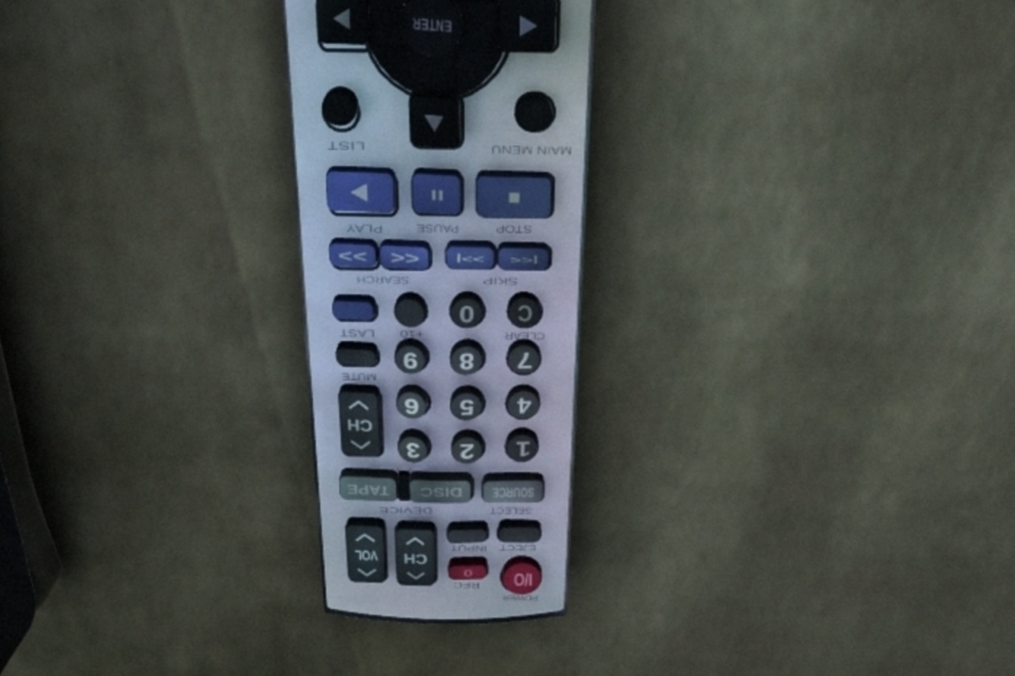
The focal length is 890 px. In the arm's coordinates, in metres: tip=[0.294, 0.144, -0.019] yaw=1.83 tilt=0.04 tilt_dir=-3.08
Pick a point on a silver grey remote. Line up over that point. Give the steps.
Silver grey remote: at (411, 9)
Spot straight below the gripper: (517, 236)
Error right in the picture ~ -0.016 m
Error up in the picture ~ 0.036 m
Picture right, in the arm's axes = (cos(yaw), sin(yaw)) = (cos(1.83), sin(1.83)) = (-0.256, 0.967)
Picture up, in the arm's axes = (-sin(yaw), cos(yaw)) = (-0.967, -0.256)
Move = error right * picture right + error up * picture up = -0.016 * (-0.256, 0.967) + 0.036 * (-0.967, -0.256) = (-0.031, -0.025) m
New position = tip + move = (0.294, 0.144) + (-0.031, -0.025) = (0.263, 0.119) m
Length of the move = sqrt((-0.031)**2 + (-0.025)**2) = 0.040 m
Lined up before the move (within 0.02 m)? 0.040 >= 0.02, so no
